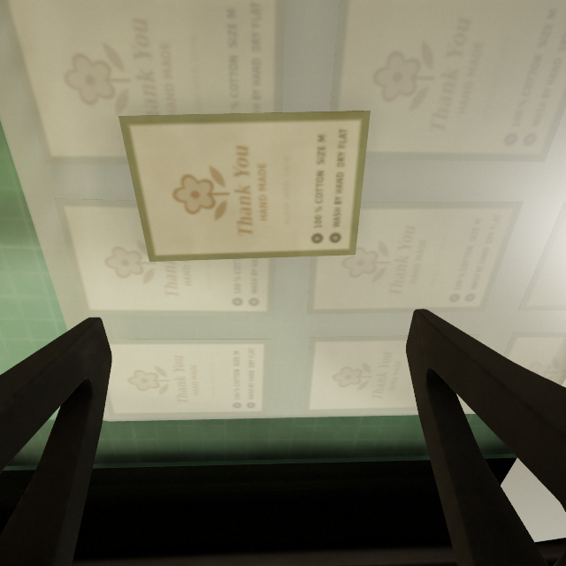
What's the distance to the point at x=396, y=451 from the camera position? Reply in plain English.
Roughly 22.3 cm from the viewpoint.

Please give distance of the point at x=233, y=423 from the point at x=422, y=520. Reply in plain English.
Close to 9.1 cm.

Depth estimate for the point at x=388, y=510, please. Reply in plain English.
I'd estimate 20.1 cm.

How long would a straight line from the point at x=396, y=451 to the point at x=179, y=477 be? Reply in plain English.
Straight line: 10.2 cm.

Please report the distance between the lens and the point at x=422, y=520. Reply in plain English.
It's about 19.9 cm away.

depth check: the point at x=179, y=477 beyond the point at x=447, y=465? (Y/N)
Y.

